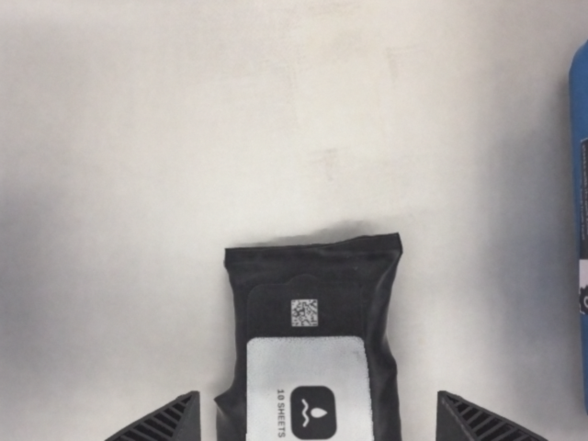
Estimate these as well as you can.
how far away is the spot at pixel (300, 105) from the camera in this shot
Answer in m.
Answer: approx. 0.218 m
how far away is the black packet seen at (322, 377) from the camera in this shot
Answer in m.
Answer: approx. 0.183 m
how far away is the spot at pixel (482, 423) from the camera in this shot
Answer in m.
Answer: approx. 0.133 m
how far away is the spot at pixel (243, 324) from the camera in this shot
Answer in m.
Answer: approx. 0.194 m
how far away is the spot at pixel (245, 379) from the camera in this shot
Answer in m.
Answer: approx. 0.188 m
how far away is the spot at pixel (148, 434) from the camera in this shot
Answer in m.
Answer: approx. 0.130 m
